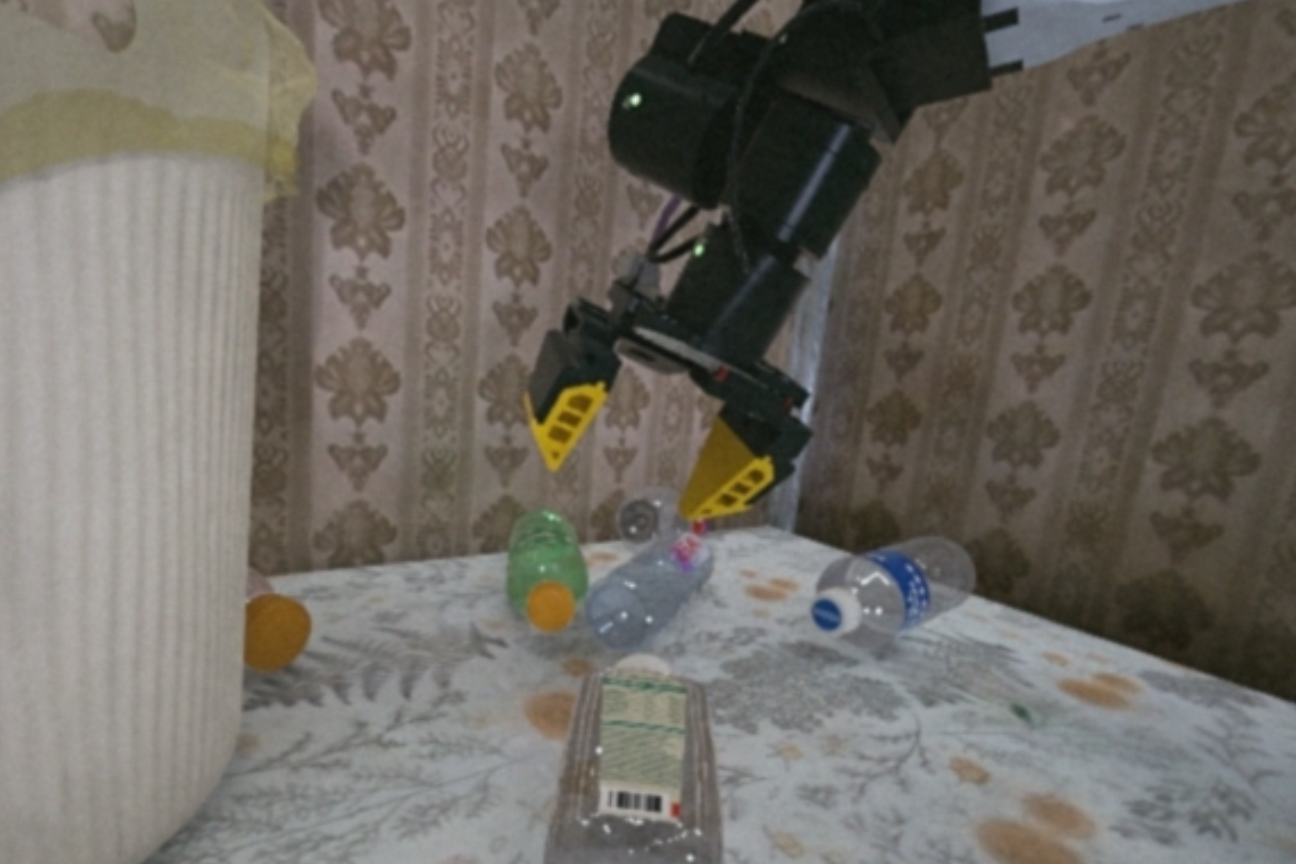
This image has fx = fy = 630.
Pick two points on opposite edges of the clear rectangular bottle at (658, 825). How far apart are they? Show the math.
True size ≈ 5.2 cm
Opposite edges: (552, 809), (723, 835)
Size in the image = √((723 − 552)² + (835 − 809)²) = 173 px
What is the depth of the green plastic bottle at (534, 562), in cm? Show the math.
True size ≈ 5.3 cm
Opposite edges: (507, 567), (581, 556)
Size in the image = √((581 − 507)² + (567 − 556)²) = 75 px
Depth = focal length × true size ÷ size in the image = 630 × 5.3 ÷ 75 = 44.5 cm
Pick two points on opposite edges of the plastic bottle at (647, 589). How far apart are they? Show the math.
True size ≈ 5.1 cm
Opposite edges: (621, 563), (676, 618)
Size in the image = √((676 − 621)² + (618 − 563)²) = 78 px
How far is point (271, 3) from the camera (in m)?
0.441
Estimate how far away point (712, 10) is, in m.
0.655
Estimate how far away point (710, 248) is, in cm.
29.0
